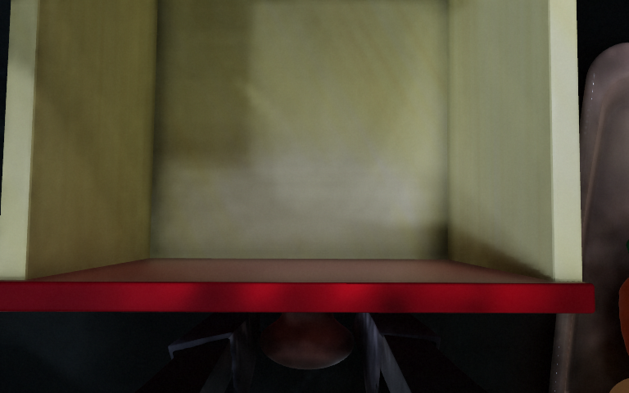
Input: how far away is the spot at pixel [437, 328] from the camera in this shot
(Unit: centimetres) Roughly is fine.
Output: Somewhere near 20 cm.
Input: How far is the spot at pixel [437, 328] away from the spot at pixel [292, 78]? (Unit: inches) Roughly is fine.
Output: Roughly 4 in.
